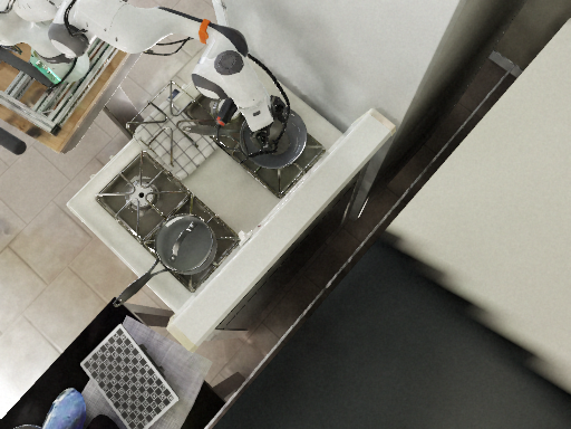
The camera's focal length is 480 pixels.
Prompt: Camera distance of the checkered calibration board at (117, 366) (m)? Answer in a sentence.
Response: The depth is 1.52 meters.

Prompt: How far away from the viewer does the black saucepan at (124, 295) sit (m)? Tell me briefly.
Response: Close to 1.30 meters.

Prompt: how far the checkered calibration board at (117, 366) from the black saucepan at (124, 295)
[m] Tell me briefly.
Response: Straight line: 0.36 meters.

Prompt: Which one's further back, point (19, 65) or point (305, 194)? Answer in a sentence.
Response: It would be point (19, 65).

